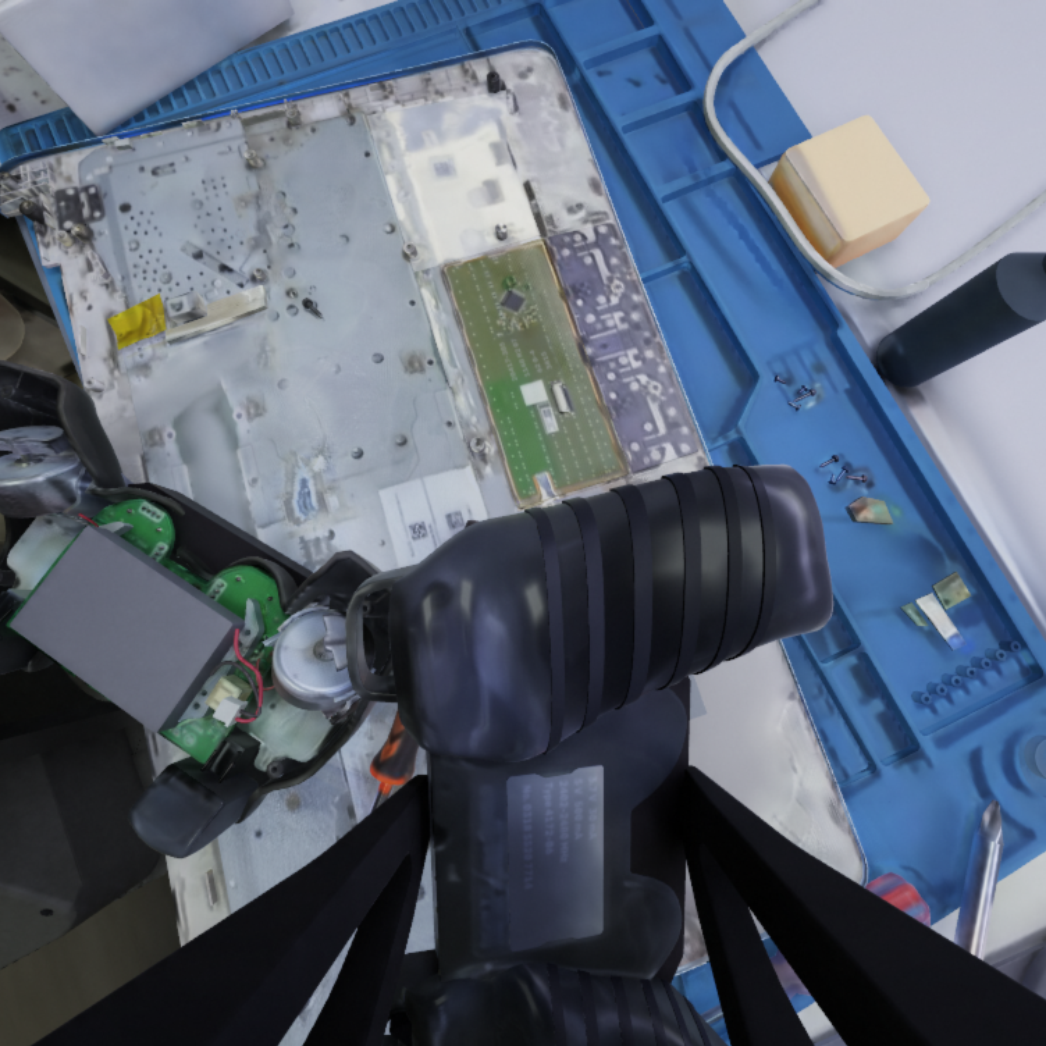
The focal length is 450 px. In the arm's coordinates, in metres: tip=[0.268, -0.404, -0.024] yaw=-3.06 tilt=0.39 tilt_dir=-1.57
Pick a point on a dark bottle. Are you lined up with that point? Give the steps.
Dark bottle: pixel (903, 356)
Where the gripper would land: (549, 724)
Gap right in the image ~ 0.145 m
Gap up in the image ~ 0.144 m
Image right, in the arm's axes = (cos(yaw), sin(yaw)) = (cos(-3.06), sin(-3.06)) = (-0.997, -0.082)
Image up, in the arm's axes = (-sin(yaw), cos(yaw)) = (0.082, -0.997)
Move = gap right * image right + gap up * image up = 0.145 * (-0.997, -0.082) + 0.144 * (0.082, -0.997) = (-0.133, -0.155) m
Goal = tip + move = (0.268, -0.404) + (-0.133, -0.155) = (0.135, -0.559) m
Distance to move = sqrt((-0.133)**2 + (-0.155)**2) = 0.204 m
Lined up (within 0.02 m)? 0.204 >= 0.02, so no
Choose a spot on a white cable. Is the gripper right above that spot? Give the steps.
White cable: pixel (886, 294)
Where the gripper would land: (549, 724)
Gap right in the image ~ 0.141 m
Gap up in the image ~ 0.172 m
Image right, in the arm's axes = (cos(yaw), sin(yaw)) = (cos(-3.06), sin(-3.06)) = (-0.997, -0.082)
Image up, in the arm's axes = (-sin(yaw), cos(yaw)) = (0.082, -0.997)
Move = gap right * image right + gap up * image up = 0.141 * (-0.997, -0.082) + 0.172 * (0.082, -0.997) = (-0.126, -0.183) m
Goal = tip + move = (0.268, -0.404) + (-0.126, -0.183) = (0.142, -0.587) m
Distance to move = sqrt((-0.126)**2 + (-0.183)**2) = 0.222 m
Lined up (within 0.02 m)? 0.222 >= 0.02, so no
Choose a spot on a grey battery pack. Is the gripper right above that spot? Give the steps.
Grey battery pack: pixel (111, 639)
Where the gripper would land: (549, 724)
Gap right in the image ~ -0.125 m
Gap up in the image ~ 0.033 m
Image right, in the arm's axes = (cos(yaw), sin(yaw)) = (cos(-3.06), sin(-3.06)) = (-0.997, -0.082)
Image up, in the arm's axes = (-sin(yaw), cos(yaw)) = (0.082, -0.997)
Move = gap right * image right + gap up * image up = -0.125 * (-0.997, -0.082) + 0.033 * (0.082, -0.997) = (0.127, -0.023) m
Goal = tip + move = (0.268, -0.404) + (0.127, -0.023) = (0.395, -0.427) m
Distance to move = sqrt(0.127**2 + (-0.023)**2) = 0.129 m
Lined up (within 0.02 m)? 0.129 >= 0.02, so no
